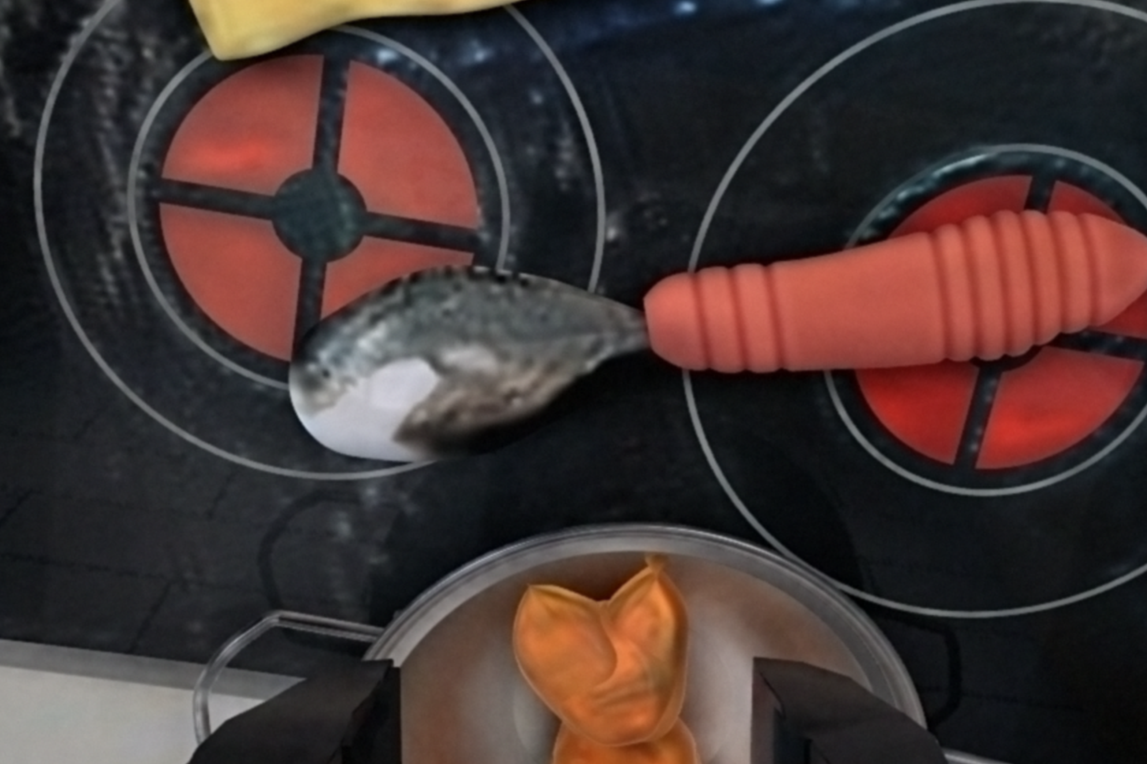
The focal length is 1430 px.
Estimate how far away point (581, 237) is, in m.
0.232
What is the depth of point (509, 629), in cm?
25.2
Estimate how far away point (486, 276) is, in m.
0.232
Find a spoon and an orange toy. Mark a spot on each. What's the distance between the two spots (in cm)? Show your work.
Spoon: at (383, 358), depth ≈ 23.1 cm
Orange toy: at (628, 658), depth ≈ 23.1 cm
Offset across the image ≈ 6.2 cm
Depth offset = 23.1 − 23.1 = 0.0 cm
Distance = √(offset across the image² + depth offset²) = √(6.2² + 0.0²) = 6.2 cm
